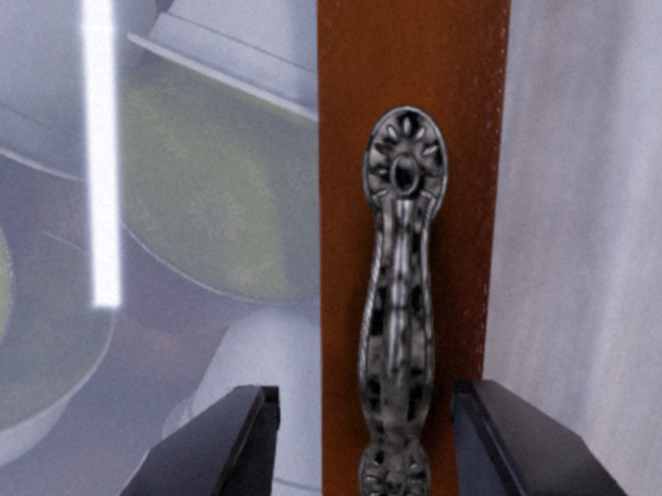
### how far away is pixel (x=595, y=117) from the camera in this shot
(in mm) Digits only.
131

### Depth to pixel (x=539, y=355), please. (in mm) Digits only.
157

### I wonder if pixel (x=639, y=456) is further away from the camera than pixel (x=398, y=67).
Yes

